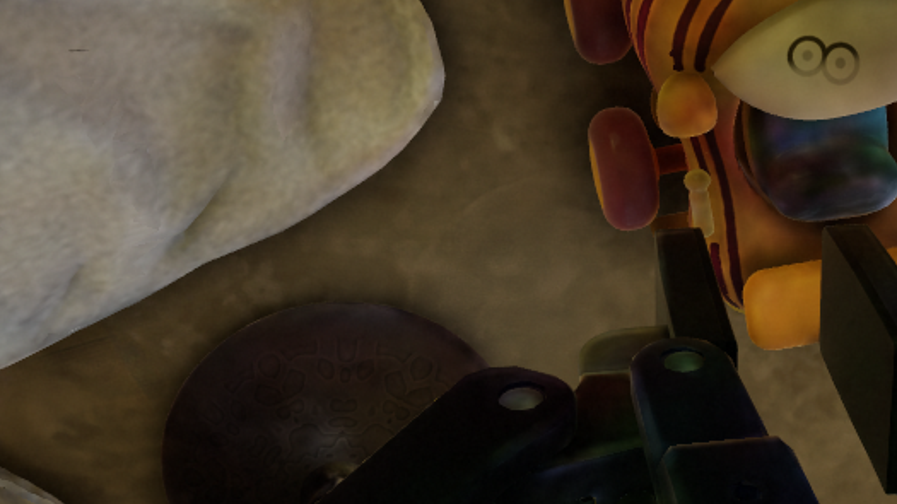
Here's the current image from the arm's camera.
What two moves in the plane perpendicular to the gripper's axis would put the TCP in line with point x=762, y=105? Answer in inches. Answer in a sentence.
Aligning the claw with point x=762, y=105 in gripper coordinates takes 0.4 in to the right and 0.5 in up.

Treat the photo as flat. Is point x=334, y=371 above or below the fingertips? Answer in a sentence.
Point x=334, y=371 appears below the fingertips in the photo.

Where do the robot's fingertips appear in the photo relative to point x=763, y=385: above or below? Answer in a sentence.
The robot's fingertips appear above point x=763, y=385 in the photo.

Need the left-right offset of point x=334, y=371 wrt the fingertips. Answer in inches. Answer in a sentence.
The sideways correction needed to align the end effector with point x=334, y=371 is 3.4 in to the left.

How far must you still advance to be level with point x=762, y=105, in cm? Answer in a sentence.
Projected onto the approach axis, the distance from the fingertips to point x=762, y=105 comes to 5.6 cm.

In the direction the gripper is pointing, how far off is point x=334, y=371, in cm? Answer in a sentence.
In the gripper's forward direction, the gap from the tips to point x=334, y=371 measures 10.5 cm.

